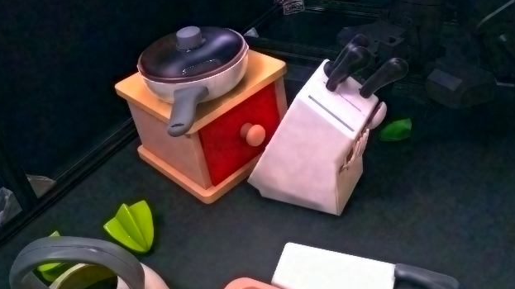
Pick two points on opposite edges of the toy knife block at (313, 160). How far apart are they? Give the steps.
Actual span ≈ 14.6 cm
Opposite edges: (290, 203), (357, 82)
Span in the image = √((357 − 290)² + (203 − 82)²) = 138 px
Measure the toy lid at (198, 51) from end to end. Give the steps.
Actual span ≈ 11.9 cm
Opposite edges: (138, 66), (244, 40)
Span in the image = √((244 − 138)² + (66 − 40)²) = 109 px
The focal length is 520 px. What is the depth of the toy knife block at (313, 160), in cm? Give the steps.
Depth = focal length × actual span / span in the image = 520 × 14.6 / 138 = 55.0 cm
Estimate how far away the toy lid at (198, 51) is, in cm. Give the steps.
Depth = focal length × actual span / span in the image = 520 × 11.9 / 109 = 56.8 cm
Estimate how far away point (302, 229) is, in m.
0.519
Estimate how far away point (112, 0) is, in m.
0.660
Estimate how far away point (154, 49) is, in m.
0.565
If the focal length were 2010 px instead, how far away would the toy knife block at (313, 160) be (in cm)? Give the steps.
Depth = focal length × actual span / span in the image = 2010 × 14.6 / 138 = 212.7 cm
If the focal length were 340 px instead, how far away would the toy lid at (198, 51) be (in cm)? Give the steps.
Depth = focal length × actual span / span in the image = 340 × 11.9 / 109 = 37.1 cm
